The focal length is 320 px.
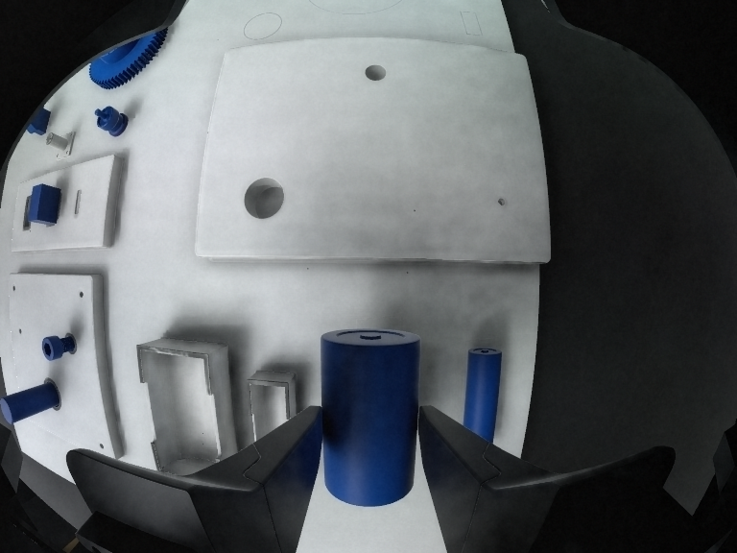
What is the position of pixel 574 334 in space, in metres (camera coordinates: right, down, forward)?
(0.106, 0.030, 0.142)

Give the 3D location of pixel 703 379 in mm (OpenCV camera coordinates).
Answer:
(254, 78, 141)

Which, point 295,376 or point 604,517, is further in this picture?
point 295,376

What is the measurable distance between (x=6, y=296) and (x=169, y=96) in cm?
20.4

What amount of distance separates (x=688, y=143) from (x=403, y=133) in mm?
231

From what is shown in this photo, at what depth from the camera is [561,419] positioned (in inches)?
5.57

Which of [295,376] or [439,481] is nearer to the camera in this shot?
[439,481]

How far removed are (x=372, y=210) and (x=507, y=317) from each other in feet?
0.25

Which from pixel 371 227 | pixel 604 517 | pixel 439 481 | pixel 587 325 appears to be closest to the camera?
pixel 604 517

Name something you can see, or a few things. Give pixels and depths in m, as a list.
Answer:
- blue bolt (66,344): 0.120 m
- blue rectangular block (50,195): 0.119 m
- thin blue cylinder (489,381): 0.120 m
- small blue round connector (118,120): 0.129 m
- large blue cylinder (362,435): 0.089 m

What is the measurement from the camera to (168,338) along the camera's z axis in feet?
0.44

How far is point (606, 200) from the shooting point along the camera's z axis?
0.14 meters

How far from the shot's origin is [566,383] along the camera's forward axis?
14.2 cm

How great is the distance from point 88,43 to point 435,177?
12.2cm

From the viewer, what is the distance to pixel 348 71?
122mm

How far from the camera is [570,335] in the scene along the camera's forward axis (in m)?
0.14

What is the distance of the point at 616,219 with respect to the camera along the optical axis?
14.2 centimetres

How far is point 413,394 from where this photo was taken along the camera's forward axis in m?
0.10
